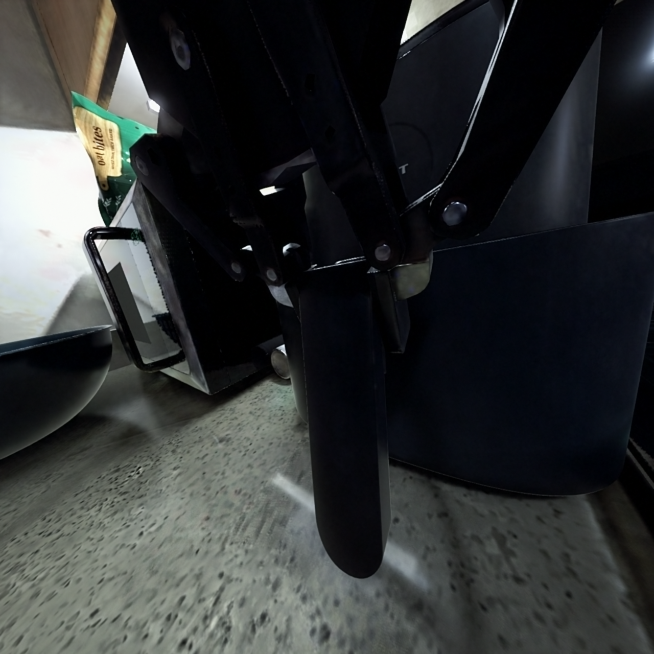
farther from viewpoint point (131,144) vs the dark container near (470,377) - point (131,144)
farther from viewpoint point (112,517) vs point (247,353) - point (247,353)
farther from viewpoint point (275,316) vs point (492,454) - point (275,316)
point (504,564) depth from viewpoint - 10.1 centimetres
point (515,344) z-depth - 9.6 centimetres
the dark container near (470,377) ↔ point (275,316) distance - 29.8 centimetres
